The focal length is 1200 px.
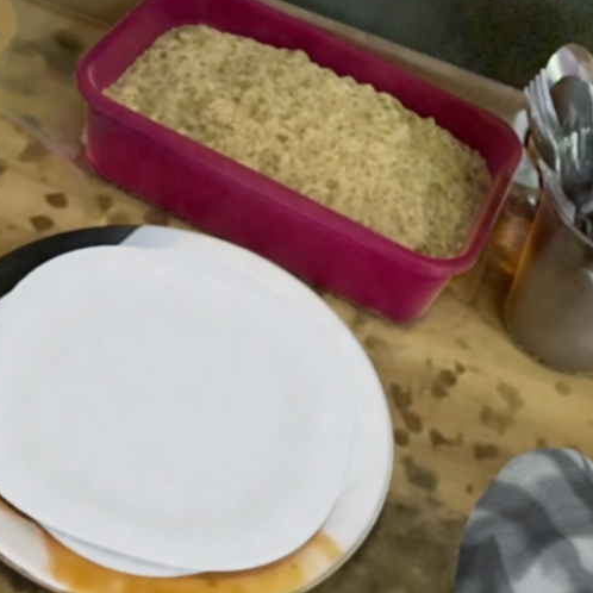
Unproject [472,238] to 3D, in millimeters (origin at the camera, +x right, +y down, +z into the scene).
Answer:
(111, -37, 758)

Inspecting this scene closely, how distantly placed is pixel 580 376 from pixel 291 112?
0.860 ft

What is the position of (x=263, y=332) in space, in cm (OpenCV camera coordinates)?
(-1.9, 2.2, 71.4)

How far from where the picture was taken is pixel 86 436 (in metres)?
0.64

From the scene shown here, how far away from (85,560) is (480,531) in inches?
7.75

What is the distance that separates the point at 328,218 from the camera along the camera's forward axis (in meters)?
0.73

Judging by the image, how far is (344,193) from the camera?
770 mm

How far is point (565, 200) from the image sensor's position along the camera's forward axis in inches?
31.51

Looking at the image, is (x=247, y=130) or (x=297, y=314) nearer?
(x=297, y=314)

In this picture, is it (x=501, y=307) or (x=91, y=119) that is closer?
(x=91, y=119)

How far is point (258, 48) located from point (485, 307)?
0.24 meters

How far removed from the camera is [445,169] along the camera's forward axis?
32.24 inches

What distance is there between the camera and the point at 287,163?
77.1 cm

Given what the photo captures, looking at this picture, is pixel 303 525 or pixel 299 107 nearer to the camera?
pixel 303 525

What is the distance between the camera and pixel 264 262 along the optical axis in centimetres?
75.1

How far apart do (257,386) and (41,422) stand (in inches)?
5.01

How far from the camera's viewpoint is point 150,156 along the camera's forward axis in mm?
767
